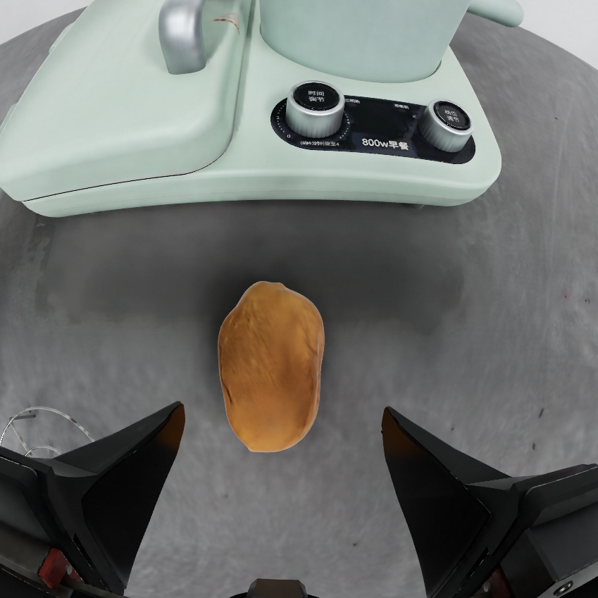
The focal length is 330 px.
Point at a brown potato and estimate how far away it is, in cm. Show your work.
Pixel: (260, 354)
Endpoints: (271, 282), (271, 452)
Size in the image = 452 - 282 = 170 px
Physical size ~ 8.6 cm
Depth = focal length * physical size / size in the image = 330 * 8.6 / 170 = 16.7 cm
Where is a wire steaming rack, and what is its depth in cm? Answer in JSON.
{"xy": [56, 411], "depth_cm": 15.7}
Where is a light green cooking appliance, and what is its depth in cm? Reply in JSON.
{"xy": [132, 122], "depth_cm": 13.2}
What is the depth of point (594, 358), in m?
0.211
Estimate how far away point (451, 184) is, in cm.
17.1
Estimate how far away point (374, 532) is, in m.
0.181
